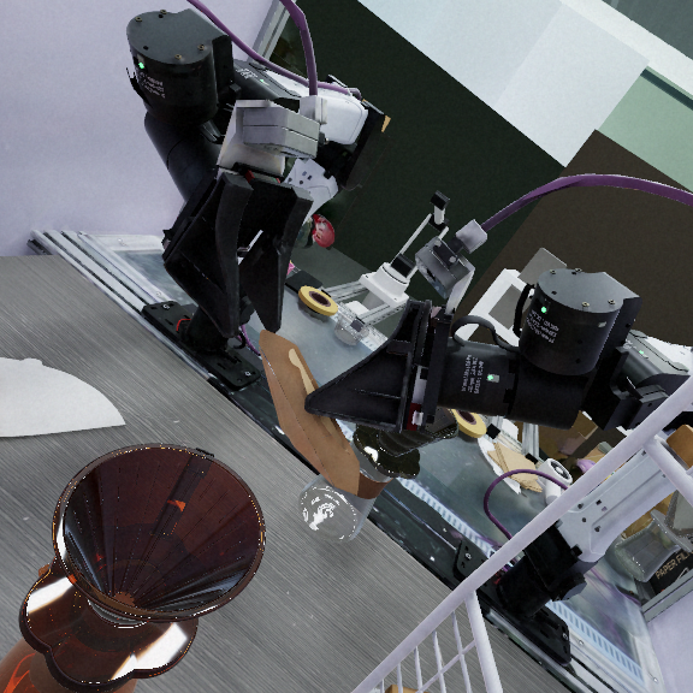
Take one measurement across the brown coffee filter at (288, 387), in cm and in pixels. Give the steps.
Actual span ≈ 15.2 cm
Edges: (259, 332), (344, 490)
Apparent span = √((344 − 259)² + (490 − 332)²) = 179 px
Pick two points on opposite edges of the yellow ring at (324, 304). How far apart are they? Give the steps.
Actual span ≈ 10.0 cm
Edges: (299, 289), (335, 313)
Apparent span = √((335 − 299)² + (313 − 289)²) = 43 px
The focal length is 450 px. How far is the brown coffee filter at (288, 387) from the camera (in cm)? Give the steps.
Distance = focal length × actual span ÷ apparent span = 450 × 15.2 ÷ 179 = 38.2 cm
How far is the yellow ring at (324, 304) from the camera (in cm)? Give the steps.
Distance = focal length × actual span ÷ apparent span = 450 × 10.0 ÷ 43 = 104.7 cm
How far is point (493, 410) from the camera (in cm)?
34.6
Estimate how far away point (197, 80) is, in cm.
33.4
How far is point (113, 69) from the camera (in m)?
0.655
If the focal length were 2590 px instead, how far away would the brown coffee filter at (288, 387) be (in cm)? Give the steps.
Distance = focal length × actual span ÷ apparent span = 2590 × 15.2 ÷ 179 = 219.9 cm
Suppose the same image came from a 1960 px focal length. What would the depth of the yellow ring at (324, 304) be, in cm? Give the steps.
Distance = focal length × actual span ÷ apparent span = 1960 × 10.0 ÷ 43 = 455.8 cm
